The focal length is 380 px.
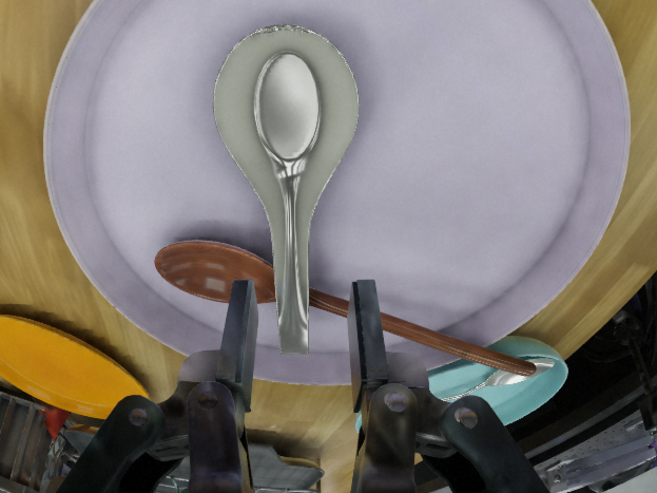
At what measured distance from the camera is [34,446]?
28.5 centimetres

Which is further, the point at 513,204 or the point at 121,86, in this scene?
the point at 513,204

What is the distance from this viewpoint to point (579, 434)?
348 mm

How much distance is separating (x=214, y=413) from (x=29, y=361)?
0.980ft

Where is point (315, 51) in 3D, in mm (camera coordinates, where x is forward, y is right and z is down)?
(107, -3, -60)

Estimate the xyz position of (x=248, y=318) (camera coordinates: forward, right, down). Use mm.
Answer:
(110, -23, 21)

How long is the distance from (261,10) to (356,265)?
0.12 meters

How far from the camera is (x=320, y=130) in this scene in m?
0.13

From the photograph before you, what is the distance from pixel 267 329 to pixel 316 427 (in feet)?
0.60

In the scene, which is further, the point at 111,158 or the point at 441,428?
the point at 111,158

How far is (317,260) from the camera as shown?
0.597 feet

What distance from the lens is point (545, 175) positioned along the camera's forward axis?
0.15m

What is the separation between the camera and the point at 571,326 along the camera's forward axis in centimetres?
25.4

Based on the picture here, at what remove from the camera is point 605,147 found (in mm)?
132

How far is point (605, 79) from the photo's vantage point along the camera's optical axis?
10.8 centimetres

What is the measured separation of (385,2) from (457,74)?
36 mm

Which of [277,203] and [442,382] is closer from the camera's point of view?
[277,203]
